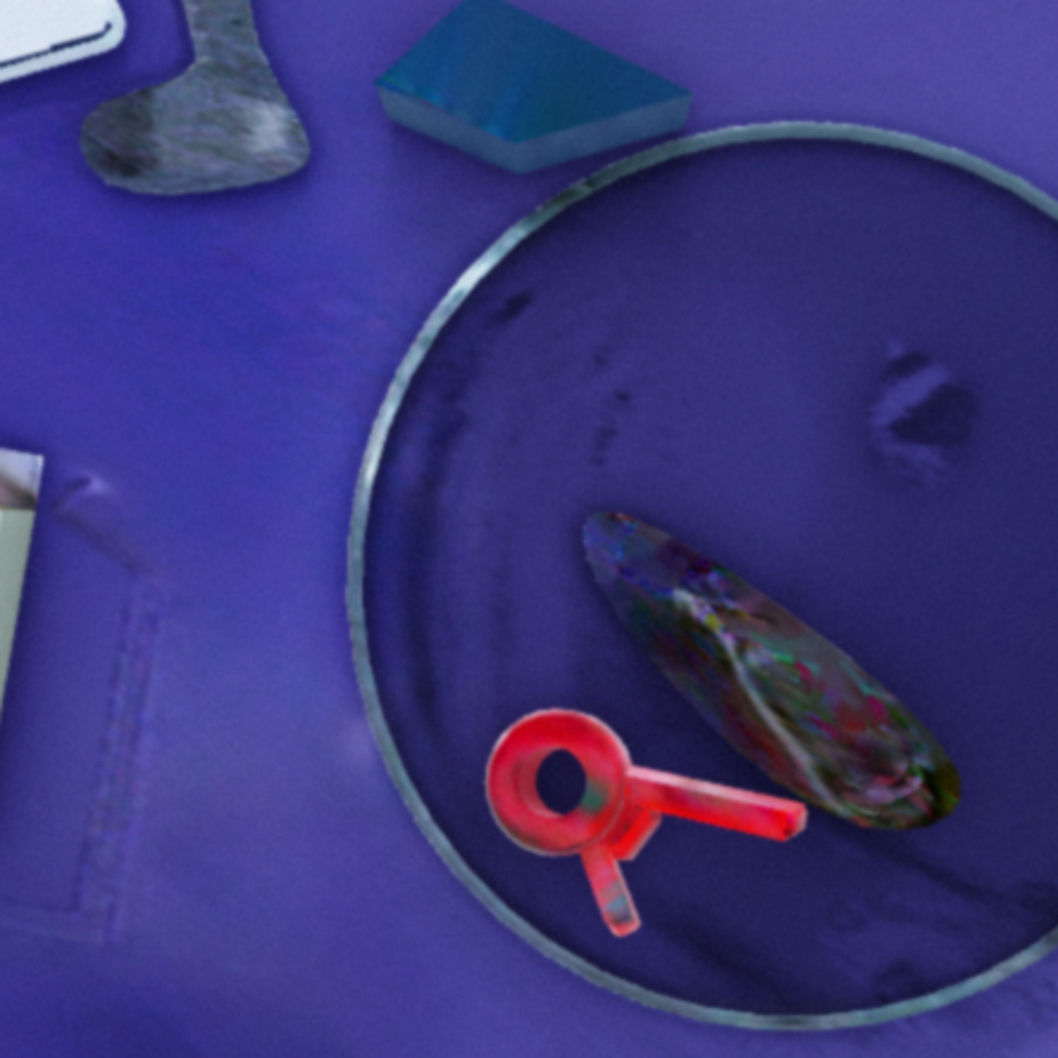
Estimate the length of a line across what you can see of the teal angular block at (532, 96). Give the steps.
True span: about 6.0 cm
Endpoints: (499, 166), (564, 31)
Apparent span = sqrt((564 - 499)^2 + (166 - 31)^2) = 150 px
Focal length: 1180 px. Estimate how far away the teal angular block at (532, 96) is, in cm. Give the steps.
Distance from the camera = focal length * true span / apparent span = 1180 * 6.0 / 150 = 47.2 cm
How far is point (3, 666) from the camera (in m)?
0.493
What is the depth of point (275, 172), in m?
0.487
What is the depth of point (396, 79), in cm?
45.3
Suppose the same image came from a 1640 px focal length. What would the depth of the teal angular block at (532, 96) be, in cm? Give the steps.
Distance from the camera = focal length * true span / apparent span = 1640 * 6.0 / 150 = 65.6 cm
